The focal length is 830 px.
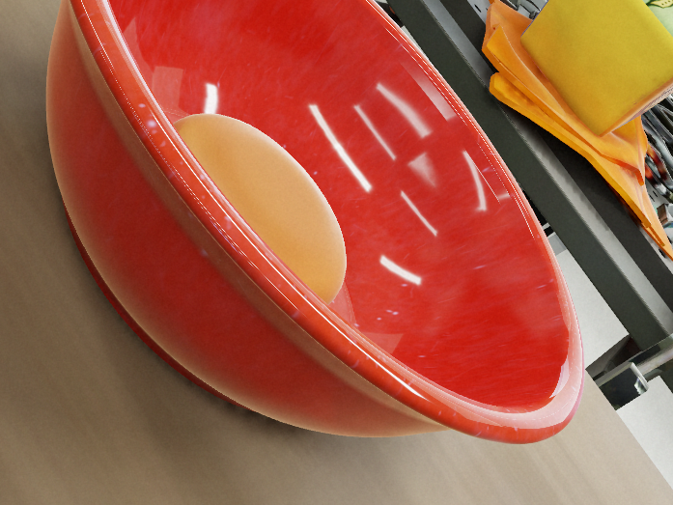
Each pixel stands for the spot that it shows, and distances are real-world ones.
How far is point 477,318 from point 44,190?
11.8 centimetres

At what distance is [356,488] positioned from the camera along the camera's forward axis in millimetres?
202

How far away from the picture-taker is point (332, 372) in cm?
14.1

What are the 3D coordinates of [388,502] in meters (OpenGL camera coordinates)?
(0.013, -0.062, -0.208)

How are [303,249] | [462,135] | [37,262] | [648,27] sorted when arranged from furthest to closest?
[648,27] → [462,135] → [303,249] → [37,262]

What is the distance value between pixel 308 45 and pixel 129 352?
0.392 feet

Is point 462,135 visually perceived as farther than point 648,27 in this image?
No

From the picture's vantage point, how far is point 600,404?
14.35 inches

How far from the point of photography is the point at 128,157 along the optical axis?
13.5cm

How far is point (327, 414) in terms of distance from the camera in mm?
157

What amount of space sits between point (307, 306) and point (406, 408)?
3.1 centimetres

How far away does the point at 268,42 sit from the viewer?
246 millimetres

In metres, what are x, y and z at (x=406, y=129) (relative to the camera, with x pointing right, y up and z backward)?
(0.022, 0.038, -0.260)

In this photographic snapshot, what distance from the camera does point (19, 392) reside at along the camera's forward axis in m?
0.146

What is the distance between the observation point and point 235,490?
17.1 cm

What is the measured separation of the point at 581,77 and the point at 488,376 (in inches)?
12.01

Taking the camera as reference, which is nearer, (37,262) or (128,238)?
(128,238)
